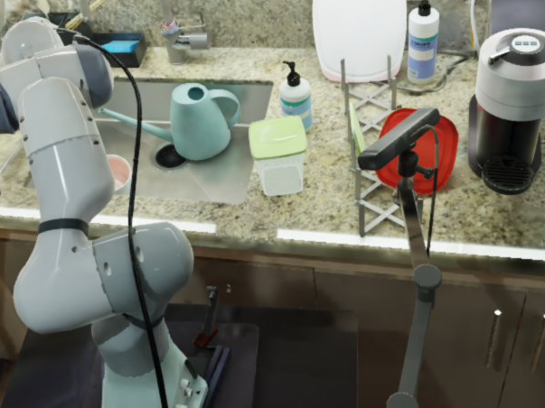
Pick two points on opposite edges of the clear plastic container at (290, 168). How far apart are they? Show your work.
Physical size ≈ 8.7 cm
Opposite edges: (260, 179), (303, 172)
Size in pixels = √((303 − 260)² + (179 − 172)²) = 44 px
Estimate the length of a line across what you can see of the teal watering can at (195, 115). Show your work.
Physical size ≈ 18.1 cm
Opposite edges: (175, 148), (212, 89)
Size in pixels = √((212 − 175)² + (148 − 89)²) = 70 px
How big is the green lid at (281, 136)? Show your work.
Physical size ≈ 11.0 cm
Opposite edges: (249, 141), (305, 133)
Size in pixels = √((305 − 249)² + (141 − 133)²) = 57 px
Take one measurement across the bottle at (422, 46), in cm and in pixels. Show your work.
Physical size ≈ 5.8 cm
Opposite edges: (408, 46), (436, 46)
Size in pixels = 436 − 408 = 28 px
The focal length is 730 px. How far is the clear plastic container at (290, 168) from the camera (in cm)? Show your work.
Distance = focal length × physical size ÷ size in pixels = 730 × 8.7 ÷ 44 = 144.3 cm
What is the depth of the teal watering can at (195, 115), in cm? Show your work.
Distance = focal length × physical size ÷ size in pixels = 730 × 18.1 ÷ 70 = 188.8 cm
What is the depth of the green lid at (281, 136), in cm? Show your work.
Distance = focal length × physical size ÷ size in pixels = 730 × 11.0 ÷ 57 = 140.9 cm
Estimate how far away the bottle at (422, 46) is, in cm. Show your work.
Distance = focal length × physical size ÷ size in pixels = 730 × 5.8 ÷ 28 = 151.2 cm
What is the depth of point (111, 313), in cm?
101.3
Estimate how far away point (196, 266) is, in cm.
160.0
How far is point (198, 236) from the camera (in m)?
1.48
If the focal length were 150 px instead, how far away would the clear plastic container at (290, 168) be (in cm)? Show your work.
Distance = focal length × physical size ÷ size in pixels = 150 × 8.7 ÷ 44 = 29.7 cm
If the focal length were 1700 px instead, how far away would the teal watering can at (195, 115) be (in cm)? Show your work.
Distance = focal length × physical size ÷ size in pixels = 1700 × 18.1 ÷ 70 = 439.6 cm
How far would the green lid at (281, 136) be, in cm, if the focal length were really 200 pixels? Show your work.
Distance = focal length × physical size ÷ size in pixels = 200 × 11.0 ÷ 57 = 38.6 cm
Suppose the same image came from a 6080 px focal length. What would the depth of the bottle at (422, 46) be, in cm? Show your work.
Distance = focal length × physical size ÷ size in pixels = 6080 × 5.8 ÷ 28 = 1259.4 cm
